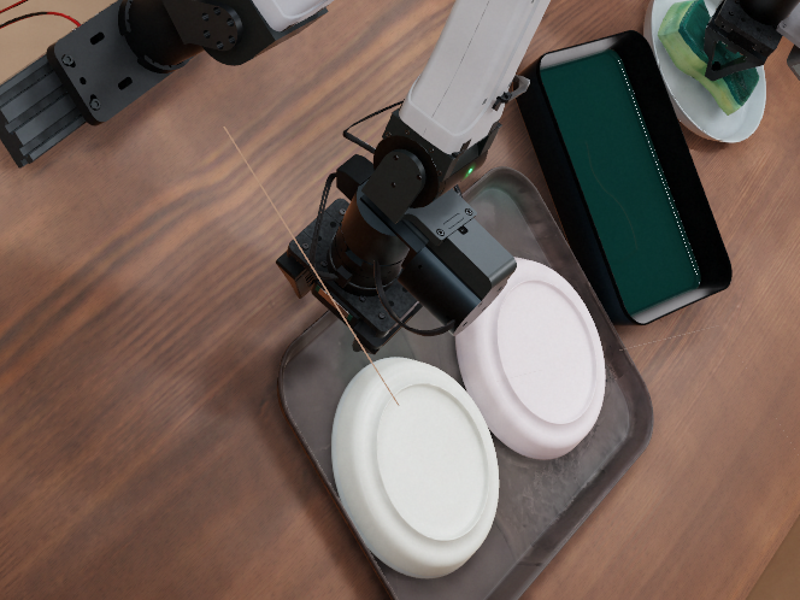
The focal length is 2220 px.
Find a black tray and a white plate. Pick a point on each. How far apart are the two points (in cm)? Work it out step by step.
Black tray: at (615, 183), depth ≈ 212.8 cm
White plate: at (427, 445), depth ≈ 182.7 cm
Gap across the image ≈ 28.4 cm
Depth gap = 212.8 - 182.7 = 30.1 cm
Total distance = sqrt(gap across the image^2 + depth gap^2) = sqrt(28.4^2 + 30.1^2) = 41.4 cm
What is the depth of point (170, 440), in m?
1.673
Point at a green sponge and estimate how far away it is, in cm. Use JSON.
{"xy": [676, 30], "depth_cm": 223.3}
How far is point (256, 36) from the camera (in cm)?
161.2
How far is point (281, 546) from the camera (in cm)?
171.7
